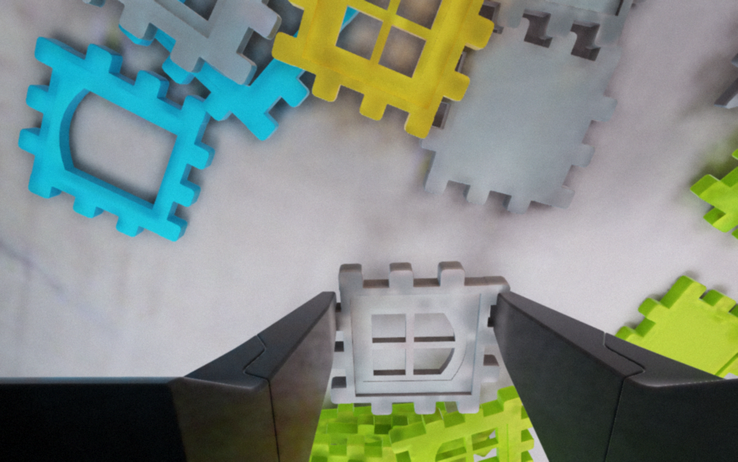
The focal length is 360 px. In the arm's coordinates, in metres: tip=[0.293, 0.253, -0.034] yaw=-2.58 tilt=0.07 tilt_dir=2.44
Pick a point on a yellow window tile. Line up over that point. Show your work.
Yellow window tile: at (447, 33)
Going straight down, the gripper lands at: (400, 268)
Error right in the picture ≈ 0.011 m
Error up in the picture ≈ 0.076 m
Picture right, in the arm's axes = (cos(yaw), sin(yaw)) = (cos(-2.58), sin(-2.58)) = (-0.846, -0.533)
Picture up, in the arm's axes = (-sin(yaw), cos(yaw)) = (0.533, -0.846)
Move = error right × picture right + error up × picture up = 0.011 × (-0.846, -0.533) + 0.076 × (0.533, -0.846) = (0.031, -0.070) m
Target = tip + move = (0.293, 0.253) + (0.031, -0.070) = (0.324, 0.183) m
Length of the move = √(0.031² + (-0.070)²) = 0.077 m
Already lined up (within 0.02 m)? 0.077 ≥ 0.02, so no
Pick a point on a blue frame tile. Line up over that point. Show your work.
Blue frame tile: at (124, 93)
Going straight down, the gripper lands at: (400, 268)
Error right in the picture ≈ -0.083 m
Error up in the picture ≈ 0.063 m
Picture right, in the arm's axes = (cos(yaw), sin(yaw)) = (cos(-2.58), sin(-2.58)) = (-0.846, -0.533)
Picture up, in the arm's axes = (-sin(yaw), cos(yaw)) = (0.533, -0.846)
Move = error right × picture right + error up × picture up = -0.083 × (-0.846, -0.533) + 0.063 × (0.533, -0.846) = (0.104, -0.009) m
Target = tip + move = (0.293, 0.253) + (0.104, -0.009) = (0.397, 0.244) m
Length of the move = √(0.104² + (-0.009)²) = 0.104 m
Already lined up (within 0.02 m)? 0.104 ≥ 0.02, so no
